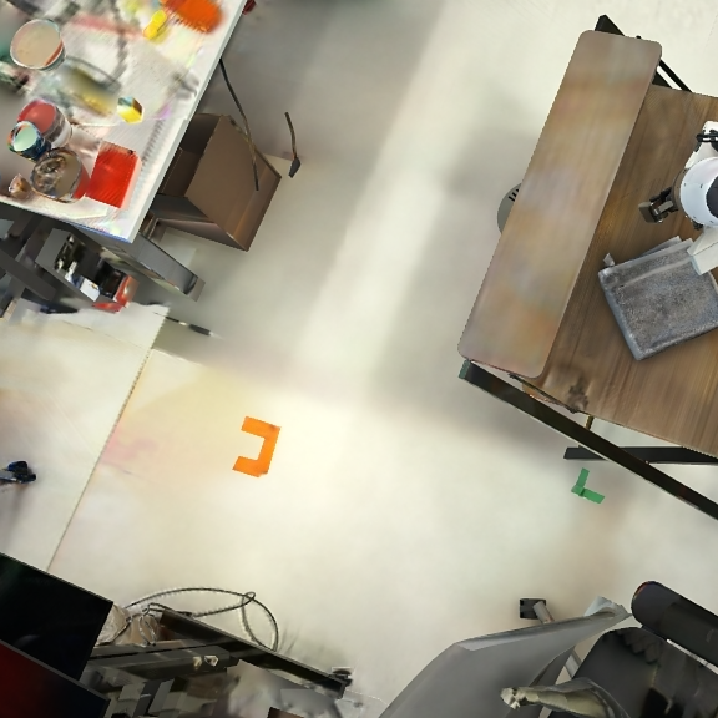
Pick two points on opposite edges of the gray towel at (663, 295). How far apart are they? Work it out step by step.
Real size ≈ 17.2 cm
Opposite edges: (643, 253), (686, 341)
Size in pixels = √((686 − 643)² + (341 − 253)²) = 98 px
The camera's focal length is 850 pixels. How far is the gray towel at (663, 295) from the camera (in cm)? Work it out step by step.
Distance from the camera = focal length × real size ÷ size in pixels = 850 × 17.2 ÷ 98 = 149.2 cm
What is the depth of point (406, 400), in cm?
225.3
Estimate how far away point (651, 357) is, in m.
1.427
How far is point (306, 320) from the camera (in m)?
2.384
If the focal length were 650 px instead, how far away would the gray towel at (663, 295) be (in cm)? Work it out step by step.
Distance from the camera = focal length × real size ÷ size in pixels = 650 × 17.2 ÷ 98 = 114.1 cm
